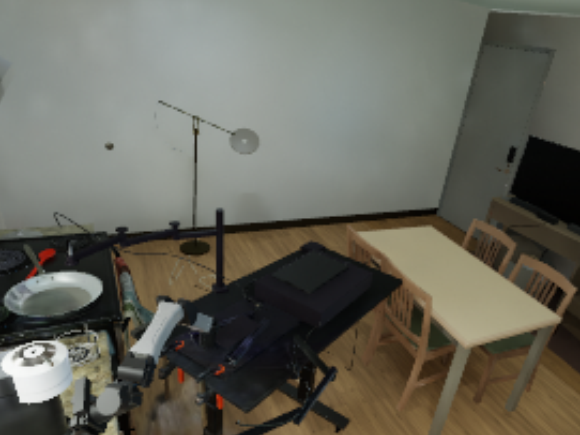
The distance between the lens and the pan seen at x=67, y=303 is 1.82 m.
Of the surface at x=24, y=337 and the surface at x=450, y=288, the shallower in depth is the surface at x=24, y=337.
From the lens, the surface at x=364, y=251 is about 2.70 m away.
